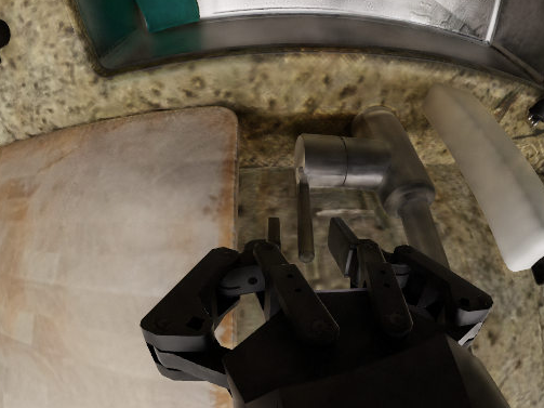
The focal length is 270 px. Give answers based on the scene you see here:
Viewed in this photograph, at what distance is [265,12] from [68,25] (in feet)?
0.755

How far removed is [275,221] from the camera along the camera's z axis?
0.161 metres

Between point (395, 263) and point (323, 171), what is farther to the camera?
point (323, 171)

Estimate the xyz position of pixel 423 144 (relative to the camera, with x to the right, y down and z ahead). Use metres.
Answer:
(0.174, -0.069, 0.270)

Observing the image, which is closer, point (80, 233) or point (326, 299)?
point (326, 299)

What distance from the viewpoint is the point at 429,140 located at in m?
0.265

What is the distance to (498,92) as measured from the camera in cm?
20.5

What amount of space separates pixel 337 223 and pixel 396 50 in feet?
0.548

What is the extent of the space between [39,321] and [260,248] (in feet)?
0.587

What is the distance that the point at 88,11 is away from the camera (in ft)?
0.539

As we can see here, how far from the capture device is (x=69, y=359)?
0.400 ft

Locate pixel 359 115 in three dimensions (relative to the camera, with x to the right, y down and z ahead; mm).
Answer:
(84, -85, 239)

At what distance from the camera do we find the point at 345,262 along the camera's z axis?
0.459ft

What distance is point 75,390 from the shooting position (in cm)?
11.2

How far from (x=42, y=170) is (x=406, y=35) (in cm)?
42.0

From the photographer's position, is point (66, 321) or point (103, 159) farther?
point (103, 159)

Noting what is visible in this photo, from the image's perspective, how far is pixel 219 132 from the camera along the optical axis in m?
0.209
